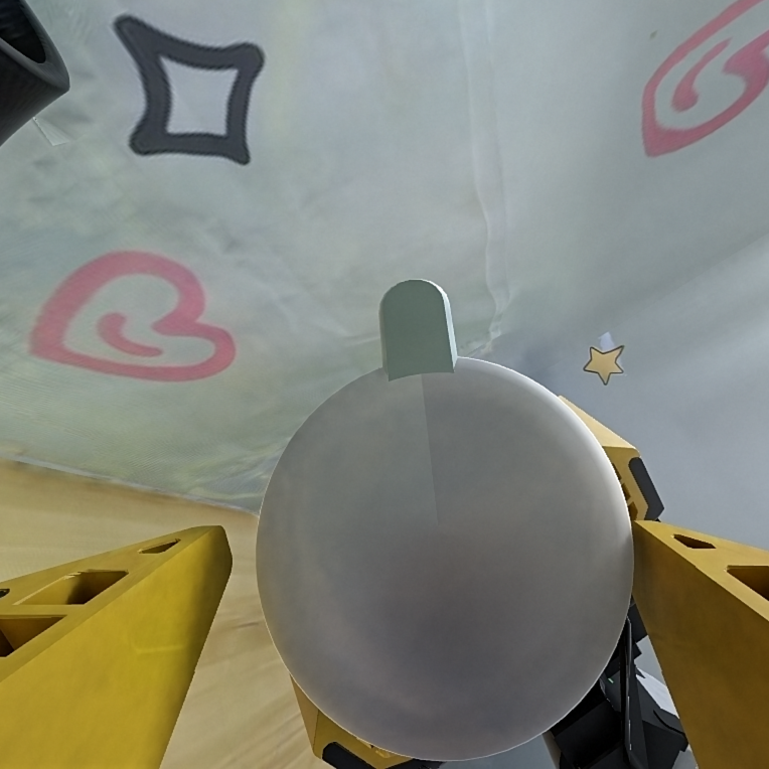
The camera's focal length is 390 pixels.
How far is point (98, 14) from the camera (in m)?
0.154
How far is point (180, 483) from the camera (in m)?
0.469
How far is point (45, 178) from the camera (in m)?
0.162
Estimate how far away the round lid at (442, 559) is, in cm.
8.0
